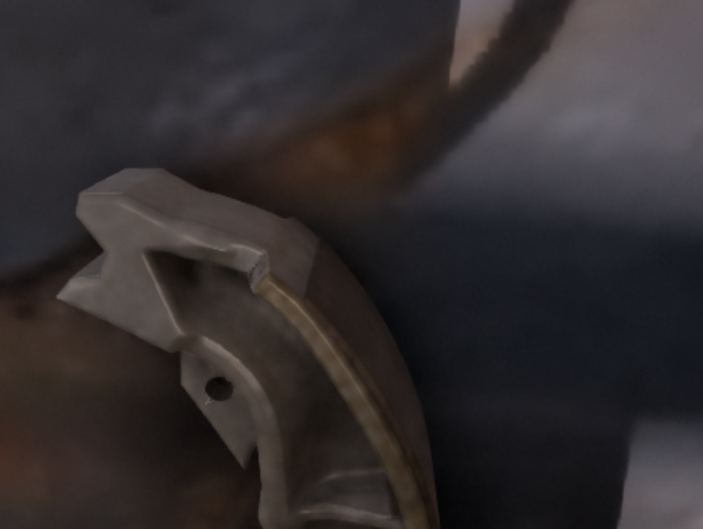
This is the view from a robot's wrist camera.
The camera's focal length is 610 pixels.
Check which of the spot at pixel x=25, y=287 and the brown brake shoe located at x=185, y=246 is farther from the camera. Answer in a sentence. Looking at the spot at pixel x=25, y=287 and the brown brake shoe located at x=185, y=246, the one further back is the spot at pixel x=25, y=287.
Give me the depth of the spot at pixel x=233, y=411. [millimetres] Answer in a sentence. The estimated depth of the spot at pixel x=233, y=411 from the camera is 85 millimetres.
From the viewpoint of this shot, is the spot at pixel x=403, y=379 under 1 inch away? No.
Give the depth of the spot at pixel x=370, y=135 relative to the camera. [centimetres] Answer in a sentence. From the viewpoint of this photo, the spot at pixel x=370, y=135 is 8.7 centimetres away.
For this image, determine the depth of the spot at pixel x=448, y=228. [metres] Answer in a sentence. Measured from the camera, the spot at pixel x=448, y=228 is 0.091 metres away.
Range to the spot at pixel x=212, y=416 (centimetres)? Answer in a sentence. The spot at pixel x=212, y=416 is at a depth of 8.5 centimetres.
